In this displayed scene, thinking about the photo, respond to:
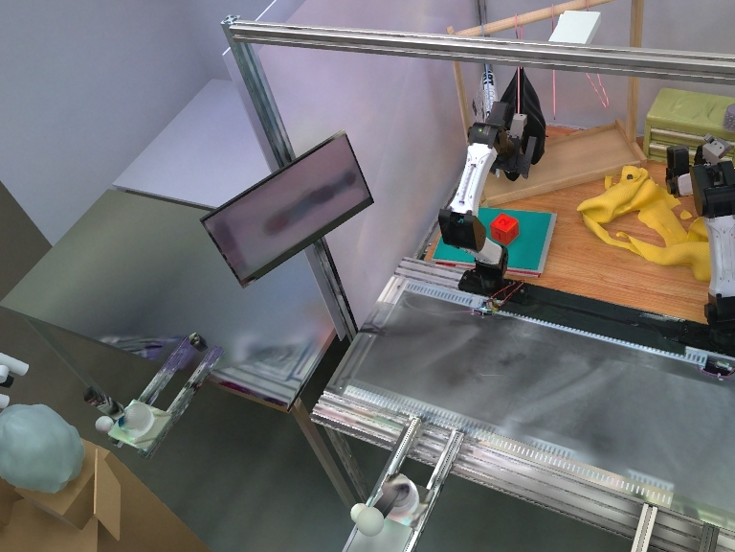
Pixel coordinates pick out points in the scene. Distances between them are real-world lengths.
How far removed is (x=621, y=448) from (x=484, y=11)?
142.4 centimetres

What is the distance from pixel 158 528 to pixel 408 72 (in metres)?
1.47

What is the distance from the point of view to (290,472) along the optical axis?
2669mm

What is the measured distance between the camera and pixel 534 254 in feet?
6.86

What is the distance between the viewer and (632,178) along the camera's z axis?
2.17 m

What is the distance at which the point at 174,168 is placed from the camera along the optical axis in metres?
2.81

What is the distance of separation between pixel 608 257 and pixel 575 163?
41.6cm

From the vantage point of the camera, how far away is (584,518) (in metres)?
1.58

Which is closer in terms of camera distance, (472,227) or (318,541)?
(472,227)

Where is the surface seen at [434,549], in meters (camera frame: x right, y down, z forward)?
(0.223, 0.915, 2.366)

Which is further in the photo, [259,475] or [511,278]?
[259,475]

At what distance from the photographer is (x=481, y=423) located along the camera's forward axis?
1.78 m

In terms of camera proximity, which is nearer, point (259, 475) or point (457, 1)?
point (457, 1)

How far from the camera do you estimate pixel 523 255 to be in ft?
6.88

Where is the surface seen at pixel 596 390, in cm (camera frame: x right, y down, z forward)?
(57.6, 28.7, 177.4)

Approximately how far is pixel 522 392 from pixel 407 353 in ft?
1.11

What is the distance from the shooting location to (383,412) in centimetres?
186.8

